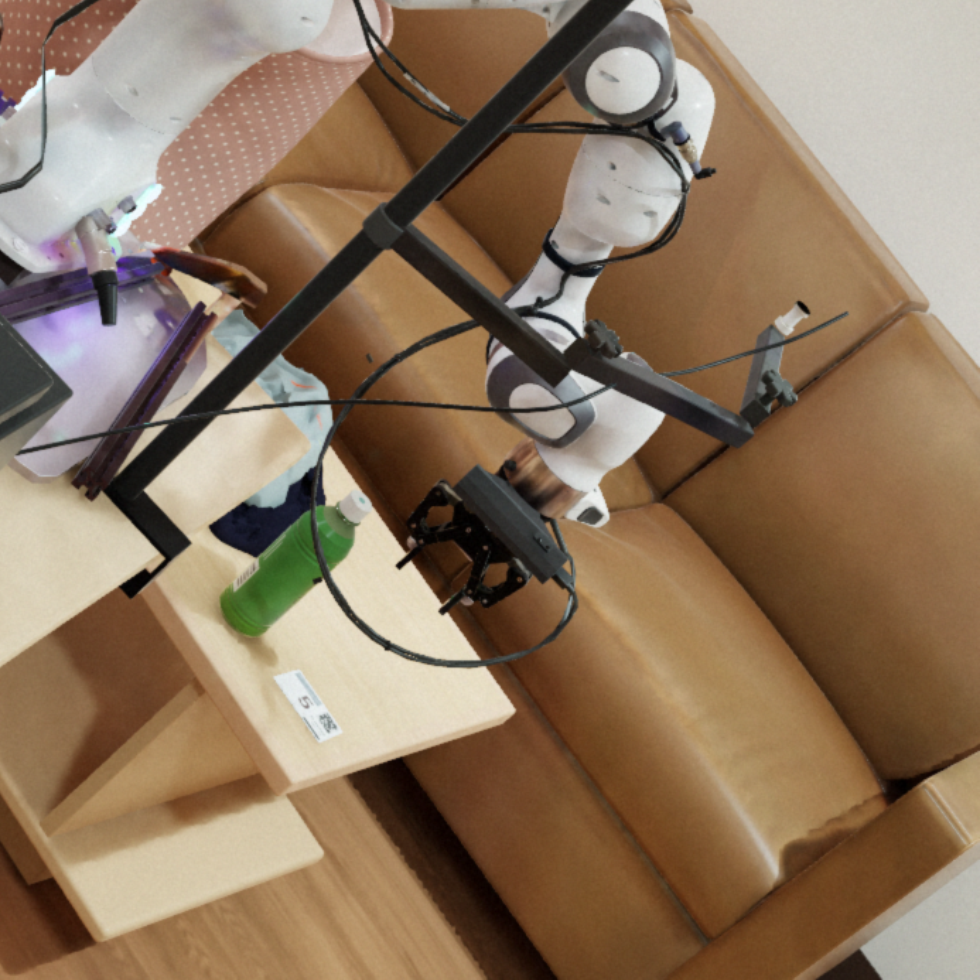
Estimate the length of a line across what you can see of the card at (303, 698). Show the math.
Physical size ≈ 8.7 cm
Edges: (286, 673), (331, 738)
Size in the image = √((331 − 286)² + (738 − 673)²) = 79 px
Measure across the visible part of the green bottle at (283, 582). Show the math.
Physical size ≈ 6.4 cm
Edges: (258, 556), (300, 599)
Size in the image = √((300 − 258)² + (599 − 556)²) = 60 px
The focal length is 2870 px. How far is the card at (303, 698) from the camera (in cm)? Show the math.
Distance = focal length × physical size / size in the image = 2870 × 8.7 / 79 = 316.1 cm
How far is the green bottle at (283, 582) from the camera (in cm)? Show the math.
Distance = focal length × physical size / size in the image = 2870 × 6.4 / 60 = 306.1 cm
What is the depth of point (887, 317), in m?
4.150
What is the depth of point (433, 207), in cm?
429.7
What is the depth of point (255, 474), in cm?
274.8
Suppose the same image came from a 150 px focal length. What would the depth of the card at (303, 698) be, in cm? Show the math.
Distance = focal length × physical size / size in the image = 150 × 8.7 / 79 = 16.5 cm
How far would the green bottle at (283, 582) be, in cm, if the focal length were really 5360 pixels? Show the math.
Distance = focal length × physical size / size in the image = 5360 × 6.4 / 60 = 571.7 cm
